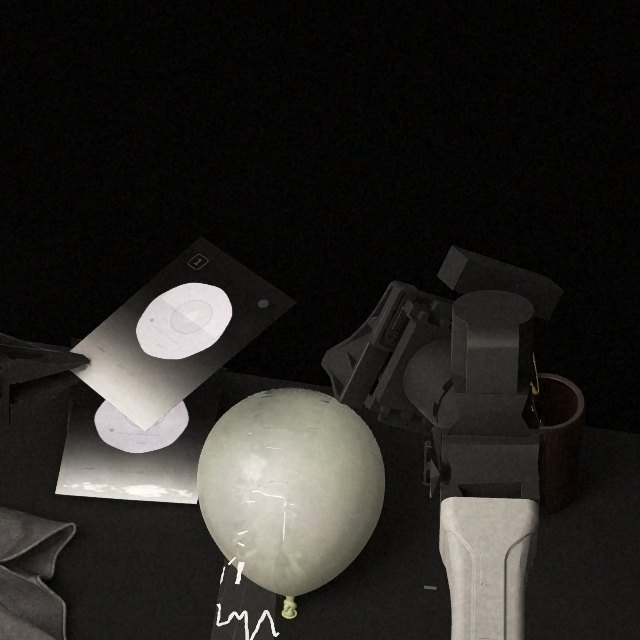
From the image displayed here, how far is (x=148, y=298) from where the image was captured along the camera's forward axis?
2091 millimetres

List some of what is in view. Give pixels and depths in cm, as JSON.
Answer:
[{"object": "white balloon", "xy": [347, 512], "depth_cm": 212.5}, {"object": "packet", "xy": [171, 357], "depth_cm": 203.4}]

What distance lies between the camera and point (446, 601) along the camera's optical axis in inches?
86.40

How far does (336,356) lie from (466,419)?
0.20 m

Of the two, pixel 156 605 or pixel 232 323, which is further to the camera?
pixel 156 605

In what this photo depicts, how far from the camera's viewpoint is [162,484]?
7.482 feet

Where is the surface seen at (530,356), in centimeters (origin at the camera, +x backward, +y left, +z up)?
(-173.5, -14.7, -2.5)

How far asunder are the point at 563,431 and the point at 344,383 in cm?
38.9

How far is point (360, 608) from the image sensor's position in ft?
7.18

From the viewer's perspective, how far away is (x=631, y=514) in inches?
89.51

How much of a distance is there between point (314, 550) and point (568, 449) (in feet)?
0.86

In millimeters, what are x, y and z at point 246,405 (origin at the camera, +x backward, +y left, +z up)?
(-2162, 64, -74)

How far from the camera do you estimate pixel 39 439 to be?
235.3 centimetres

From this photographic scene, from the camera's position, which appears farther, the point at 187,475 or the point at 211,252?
the point at 187,475

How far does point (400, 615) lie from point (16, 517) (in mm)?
358

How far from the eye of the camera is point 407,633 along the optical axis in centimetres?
216.7

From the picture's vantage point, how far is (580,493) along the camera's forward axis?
2294 mm
